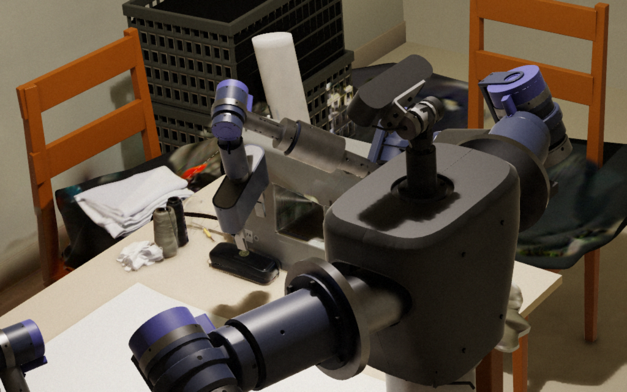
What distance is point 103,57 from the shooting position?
12.605ft

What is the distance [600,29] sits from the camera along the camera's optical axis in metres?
3.88

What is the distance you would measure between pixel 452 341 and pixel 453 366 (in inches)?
1.88

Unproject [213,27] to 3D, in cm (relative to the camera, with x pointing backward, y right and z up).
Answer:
(-423.5, -27.9, 47.0)

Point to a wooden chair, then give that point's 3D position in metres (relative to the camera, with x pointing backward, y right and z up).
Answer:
(127, 124), at (-3.962, -0.485, 0.186)

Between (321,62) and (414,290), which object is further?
(321,62)

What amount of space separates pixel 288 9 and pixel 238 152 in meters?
1.72

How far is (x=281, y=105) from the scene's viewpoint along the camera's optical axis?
433.7 cm

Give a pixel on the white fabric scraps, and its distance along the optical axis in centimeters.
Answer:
[144, 249], 327.7 centimeters

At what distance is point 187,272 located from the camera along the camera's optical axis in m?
3.23

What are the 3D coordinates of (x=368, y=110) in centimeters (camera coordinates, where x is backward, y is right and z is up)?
(-207.8, 7.5, 11.7)

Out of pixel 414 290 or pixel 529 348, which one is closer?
pixel 414 290

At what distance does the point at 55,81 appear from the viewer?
147.17 inches

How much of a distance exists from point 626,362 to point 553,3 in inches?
40.62

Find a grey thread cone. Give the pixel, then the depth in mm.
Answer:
(169, 250), 3277 mm

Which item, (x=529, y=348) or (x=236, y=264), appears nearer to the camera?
(x=236, y=264)

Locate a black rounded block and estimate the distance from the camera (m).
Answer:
(235,261), 3.186 m

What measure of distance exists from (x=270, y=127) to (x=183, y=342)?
2.948ft

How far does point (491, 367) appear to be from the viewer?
3.19m

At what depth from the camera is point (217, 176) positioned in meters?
4.05

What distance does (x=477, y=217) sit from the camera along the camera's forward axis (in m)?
2.13
